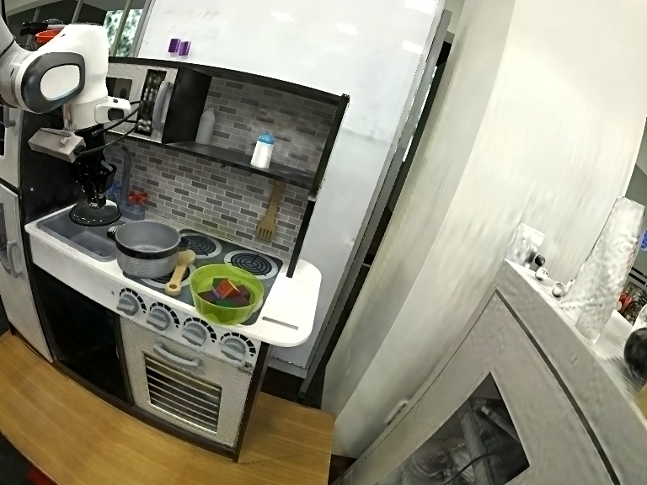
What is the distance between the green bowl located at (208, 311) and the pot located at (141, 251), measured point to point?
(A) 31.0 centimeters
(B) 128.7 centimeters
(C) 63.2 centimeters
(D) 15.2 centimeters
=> (D)
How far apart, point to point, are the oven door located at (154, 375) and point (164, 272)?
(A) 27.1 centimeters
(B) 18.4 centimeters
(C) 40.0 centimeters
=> (A)
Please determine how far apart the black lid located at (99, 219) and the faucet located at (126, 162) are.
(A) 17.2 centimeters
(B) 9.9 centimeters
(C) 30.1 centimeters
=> (A)
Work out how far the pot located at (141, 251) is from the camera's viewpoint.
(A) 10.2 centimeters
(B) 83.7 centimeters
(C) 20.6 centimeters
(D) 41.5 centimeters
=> (D)
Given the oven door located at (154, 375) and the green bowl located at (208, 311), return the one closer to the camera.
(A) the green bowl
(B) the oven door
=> (A)
